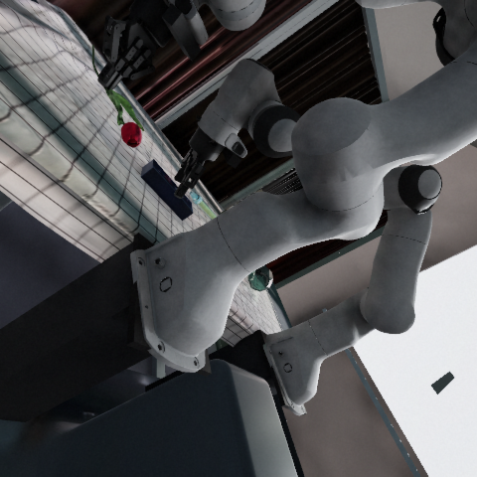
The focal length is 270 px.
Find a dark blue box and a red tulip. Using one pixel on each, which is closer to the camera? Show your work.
Dark blue box: pixel (153, 179), depth ~ 63.9 cm
Red tulip: pixel (130, 134), depth ~ 43.9 cm
Depths: 43.9 < 63.9
Answer: red tulip
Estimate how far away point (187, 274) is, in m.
0.380
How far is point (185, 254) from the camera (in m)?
0.398
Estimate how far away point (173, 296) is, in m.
0.373
